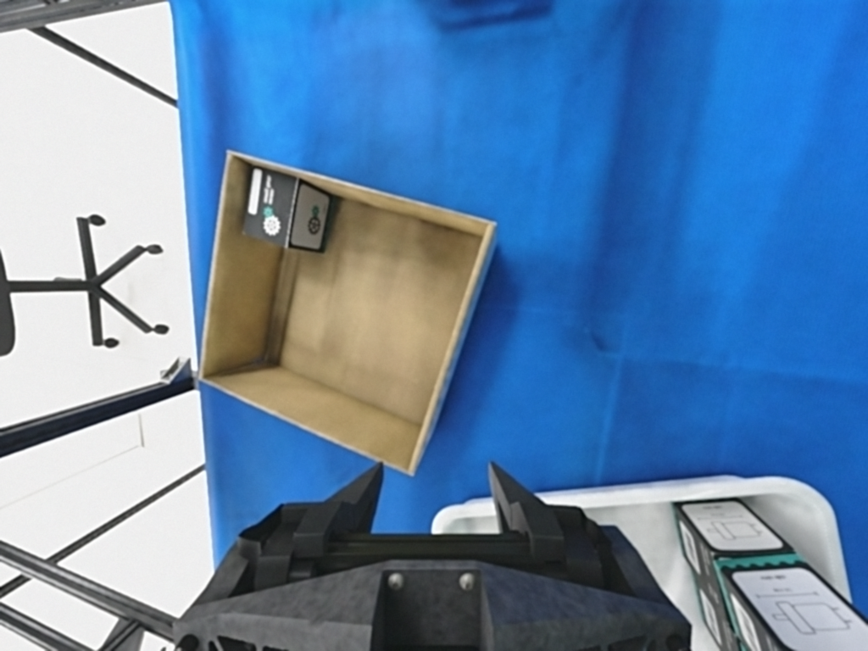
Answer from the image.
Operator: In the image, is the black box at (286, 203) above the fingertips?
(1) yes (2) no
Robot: (1)
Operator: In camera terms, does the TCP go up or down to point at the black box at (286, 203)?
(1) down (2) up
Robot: (2)
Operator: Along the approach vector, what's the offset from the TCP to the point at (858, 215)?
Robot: 17 mm
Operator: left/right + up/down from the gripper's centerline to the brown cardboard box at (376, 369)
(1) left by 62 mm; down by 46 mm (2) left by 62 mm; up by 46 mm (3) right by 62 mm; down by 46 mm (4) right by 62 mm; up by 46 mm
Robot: (2)
